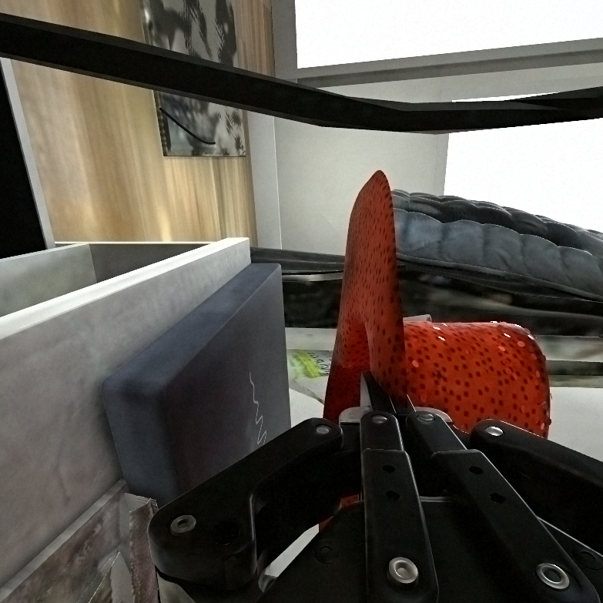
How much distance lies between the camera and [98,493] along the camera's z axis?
225 mm

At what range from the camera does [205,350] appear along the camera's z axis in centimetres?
26.3

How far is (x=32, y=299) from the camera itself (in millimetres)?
409

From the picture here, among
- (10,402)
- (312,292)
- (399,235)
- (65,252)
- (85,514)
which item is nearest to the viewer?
(10,402)

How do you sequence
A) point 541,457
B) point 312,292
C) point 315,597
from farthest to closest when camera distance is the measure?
1. point 312,292
2. point 541,457
3. point 315,597

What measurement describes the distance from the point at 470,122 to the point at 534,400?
6.51 inches

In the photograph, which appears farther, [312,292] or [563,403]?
[563,403]

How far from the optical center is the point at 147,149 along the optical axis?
1257 millimetres

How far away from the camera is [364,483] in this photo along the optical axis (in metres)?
0.086

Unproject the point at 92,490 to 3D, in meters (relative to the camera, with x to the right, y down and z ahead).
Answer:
(-0.120, 0.109, 0.219)

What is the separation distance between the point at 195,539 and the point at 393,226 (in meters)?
0.123

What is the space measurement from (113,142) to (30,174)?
0.760 metres

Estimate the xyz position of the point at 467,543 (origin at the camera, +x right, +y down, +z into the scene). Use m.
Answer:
(0.033, 0.049, 0.077)

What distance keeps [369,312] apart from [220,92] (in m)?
0.122

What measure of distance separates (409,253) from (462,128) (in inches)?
20.23

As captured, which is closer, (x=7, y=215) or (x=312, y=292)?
(x=7, y=215)

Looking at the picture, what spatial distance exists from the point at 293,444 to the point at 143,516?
0.170m

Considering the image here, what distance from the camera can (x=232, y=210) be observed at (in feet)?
6.309

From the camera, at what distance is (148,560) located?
22.5 cm

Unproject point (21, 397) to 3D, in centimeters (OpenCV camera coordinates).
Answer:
(-12.8, 4.4, 17.7)

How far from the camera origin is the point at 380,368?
0.485 feet

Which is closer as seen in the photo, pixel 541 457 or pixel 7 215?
pixel 541 457

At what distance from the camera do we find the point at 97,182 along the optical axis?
104.8cm
